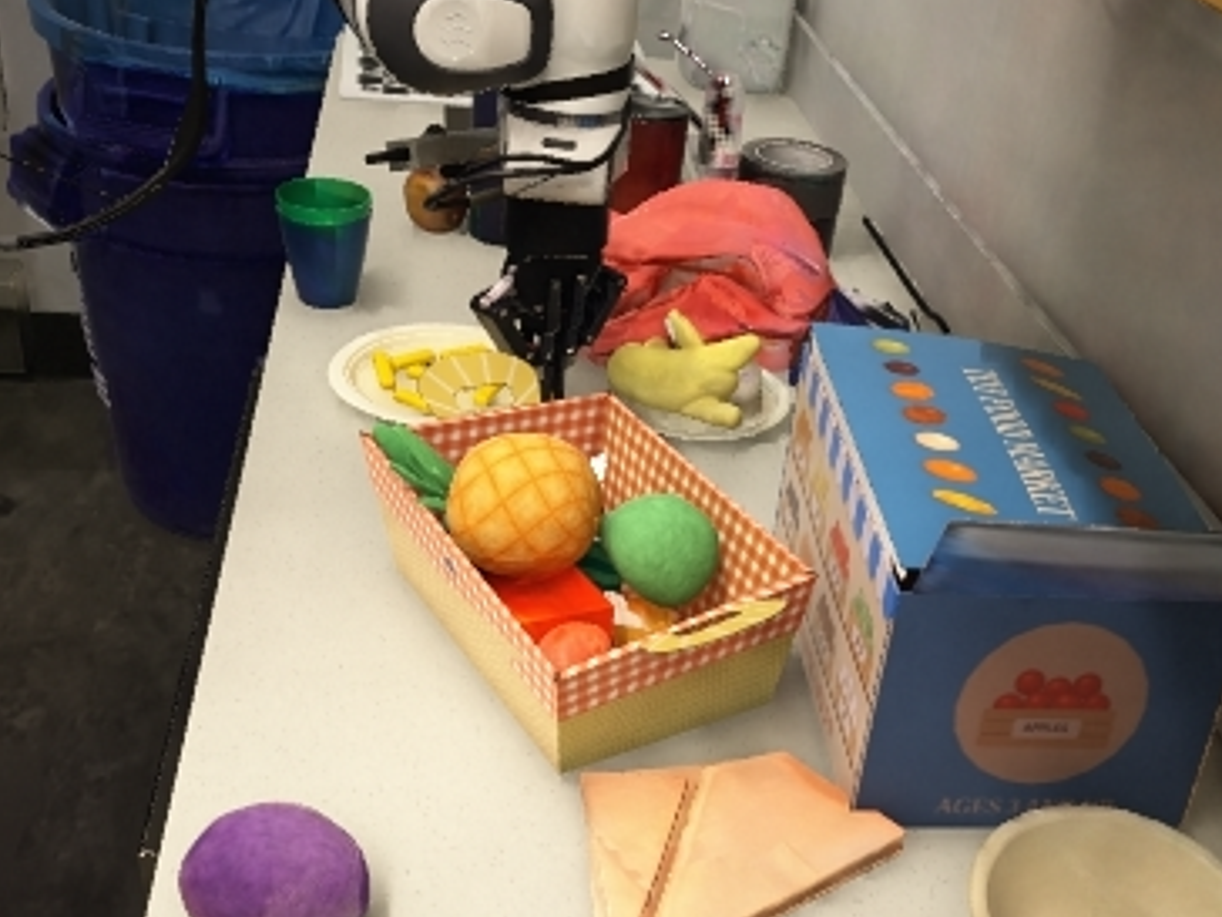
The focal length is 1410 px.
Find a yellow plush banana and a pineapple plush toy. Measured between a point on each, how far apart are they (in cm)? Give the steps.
Yellow plush banana: at (713, 371), depth ~ 111.5 cm
Pineapple plush toy: at (508, 529), depth ~ 79.3 cm
Gap across the image ~ 16.8 cm
Depth gap = 111.5 - 79.3 = 32.2 cm
Distance = sqrt(gap across the image**2 + depth gap**2) = sqrt(16.8**2 + 32.2**2) = 36.3 cm
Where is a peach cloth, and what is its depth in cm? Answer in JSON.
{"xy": [783, 821], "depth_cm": 75.4}
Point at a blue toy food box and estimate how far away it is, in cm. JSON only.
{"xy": [1042, 663], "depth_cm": 72.6}
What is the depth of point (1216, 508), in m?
0.914
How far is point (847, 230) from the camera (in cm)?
155.8
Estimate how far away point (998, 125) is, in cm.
127.1
